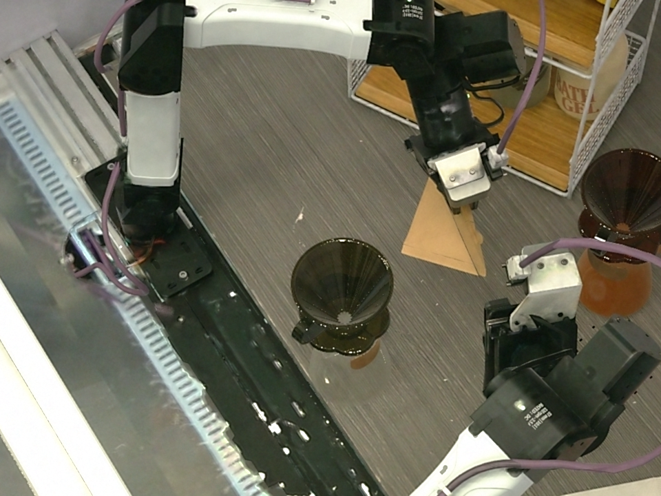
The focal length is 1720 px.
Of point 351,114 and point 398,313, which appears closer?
point 398,313

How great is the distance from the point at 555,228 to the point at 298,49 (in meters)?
0.40

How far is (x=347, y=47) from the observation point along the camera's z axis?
5.462ft

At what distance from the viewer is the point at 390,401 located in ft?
6.34

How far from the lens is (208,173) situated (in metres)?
2.08

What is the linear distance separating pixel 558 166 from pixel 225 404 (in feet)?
1.61

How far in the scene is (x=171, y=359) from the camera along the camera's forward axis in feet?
6.44

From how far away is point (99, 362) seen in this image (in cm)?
196.4

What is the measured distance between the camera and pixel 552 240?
2.02 meters

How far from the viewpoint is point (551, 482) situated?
6.172 ft

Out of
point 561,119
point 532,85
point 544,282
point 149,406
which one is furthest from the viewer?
point 561,119

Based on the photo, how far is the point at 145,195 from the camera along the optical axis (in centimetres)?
191.4

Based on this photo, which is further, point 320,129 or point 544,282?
point 320,129

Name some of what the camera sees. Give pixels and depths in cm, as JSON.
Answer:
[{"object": "white wire rack", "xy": [608, 23], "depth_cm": 177.8}, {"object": "brown coffee filter", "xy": [445, 249], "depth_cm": 186.9}, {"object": "dark brown dripper", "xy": [616, 195], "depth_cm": 186.7}]

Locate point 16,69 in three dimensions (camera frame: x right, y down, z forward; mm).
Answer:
(-394, -223, 2160)

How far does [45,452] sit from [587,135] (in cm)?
123.6

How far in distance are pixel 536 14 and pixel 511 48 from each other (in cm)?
19.5

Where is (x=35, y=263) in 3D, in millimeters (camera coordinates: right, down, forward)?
(-347, 18, 2028)
